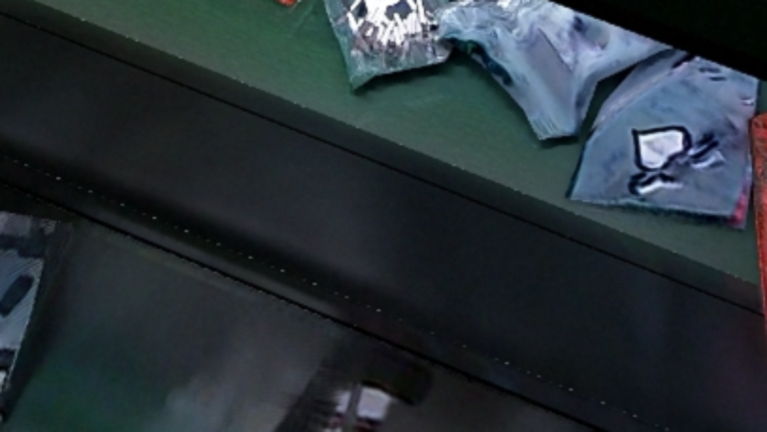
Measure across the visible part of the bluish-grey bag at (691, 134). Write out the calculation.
Actual size ~ 18.8 cm
Opposite edges: (595, 118), (749, 145)
Size in the image = sqrt((749 - 595)**2 + (145 - 118)**2) = 156 px
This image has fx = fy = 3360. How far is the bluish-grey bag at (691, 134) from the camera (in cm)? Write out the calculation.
Depth = focal length * actual size / size in the image = 3360 * 18.8 / 156 = 404.9 cm
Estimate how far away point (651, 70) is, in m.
4.072
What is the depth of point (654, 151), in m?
3.998
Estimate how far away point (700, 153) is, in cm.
399.2
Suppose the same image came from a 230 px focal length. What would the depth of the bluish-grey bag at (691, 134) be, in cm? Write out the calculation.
Depth = focal length * actual size / size in the image = 230 * 18.8 / 156 = 27.7 cm
